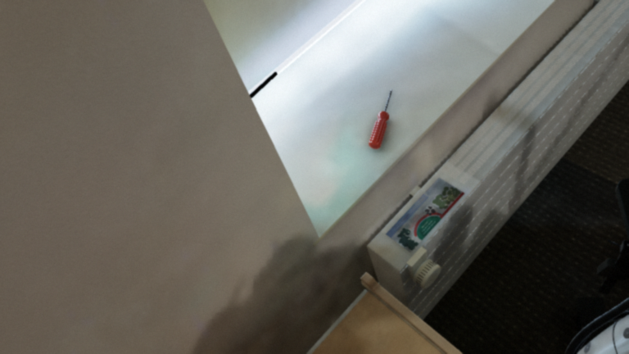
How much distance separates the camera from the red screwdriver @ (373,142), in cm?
105.1 cm

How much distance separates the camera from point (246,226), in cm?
78.5 cm

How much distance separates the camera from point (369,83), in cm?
119.2 cm

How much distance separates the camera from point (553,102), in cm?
122.0 cm

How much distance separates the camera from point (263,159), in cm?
72.6 cm

